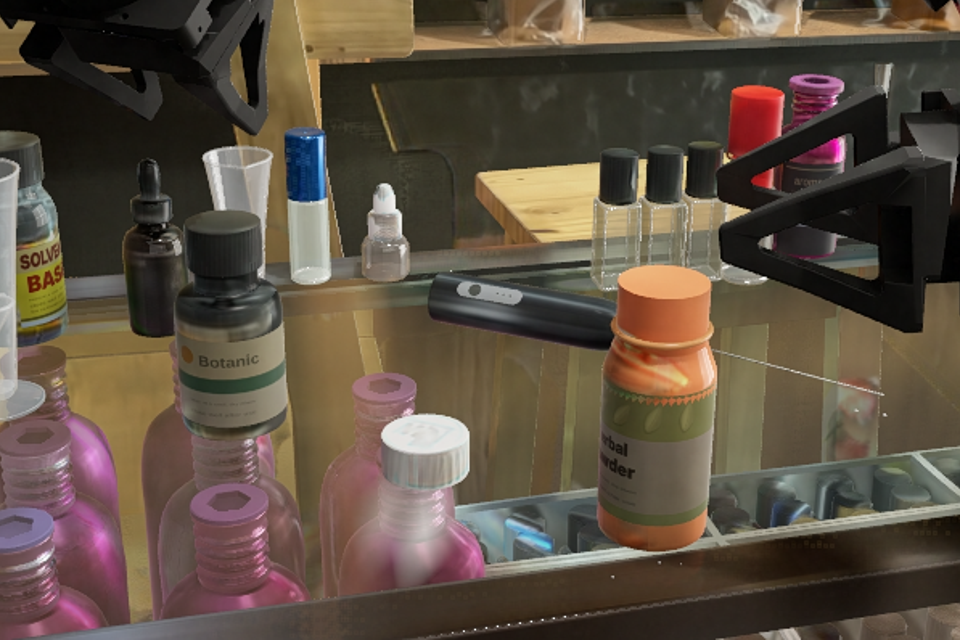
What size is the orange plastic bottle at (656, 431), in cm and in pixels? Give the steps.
Real size ≈ 12.3 cm
Edges: (652, 551), (663, 265)
Size in pixels = √((663 - 652)² + (551 - 265)²) = 286 px
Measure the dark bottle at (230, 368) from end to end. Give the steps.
Real size ≈ 8.1 cm
Edges: (226, 278), (234, 440)
Size in pixels = √((234 - 226)² + (440 - 278)²) = 162 px
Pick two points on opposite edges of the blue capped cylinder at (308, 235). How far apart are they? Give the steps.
Real size ≈ 5.3 cm
Edges: (307, 202), (311, 284)
Size in pixels = √((311 - 307)² + (284 - 202)²) = 82 px
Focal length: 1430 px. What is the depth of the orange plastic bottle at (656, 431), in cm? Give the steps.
Depth = focal length · real size / size in pixels = 1430 · 12.3 / 286 = 61.5 cm
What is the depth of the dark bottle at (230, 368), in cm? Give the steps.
Depth = focal length · real size / size in pixels = 1430 · 8.1 / 162 = 71.5 cm
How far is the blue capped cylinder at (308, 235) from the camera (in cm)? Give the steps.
Depth = focal length · real size / size in pixels = 1430 · 5.3 / 82 = 92.4 cm
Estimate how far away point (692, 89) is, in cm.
193.6
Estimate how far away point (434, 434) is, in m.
0.671
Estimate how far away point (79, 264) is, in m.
1.794
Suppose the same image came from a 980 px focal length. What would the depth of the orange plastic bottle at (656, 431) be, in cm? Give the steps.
Depth = focal length · real size / size in pixels = 980 · 12.3 / 286 = 42.1 cm
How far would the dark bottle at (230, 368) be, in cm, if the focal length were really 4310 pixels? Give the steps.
Depth = focal length · real size / size in pixels = 4310 · 8.1 / 162 = 215.5 cm
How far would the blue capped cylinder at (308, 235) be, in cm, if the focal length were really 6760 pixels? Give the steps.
Depth = focal length · real size / size in pixels = 6760 · 5.3 / 82 = 436.9 cm
